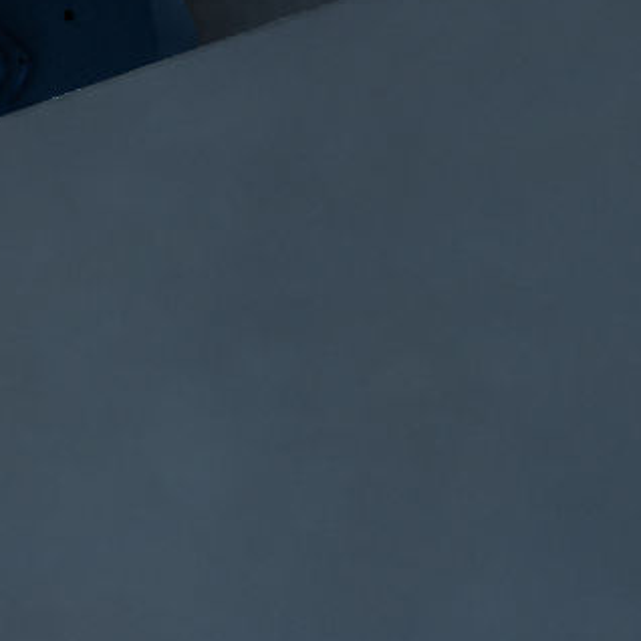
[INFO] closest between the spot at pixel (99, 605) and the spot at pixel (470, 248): spot at pixel (470, 248)
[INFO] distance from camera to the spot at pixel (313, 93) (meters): 0.23
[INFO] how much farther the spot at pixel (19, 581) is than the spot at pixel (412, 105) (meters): 0.05
